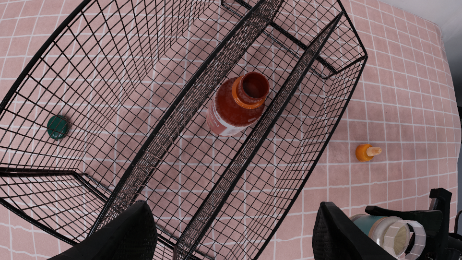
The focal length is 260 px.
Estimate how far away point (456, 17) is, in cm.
55.9
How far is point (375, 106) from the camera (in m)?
0.472
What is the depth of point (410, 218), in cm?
19.8
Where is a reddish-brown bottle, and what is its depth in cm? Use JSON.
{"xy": [250, 95], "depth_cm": 22.1}
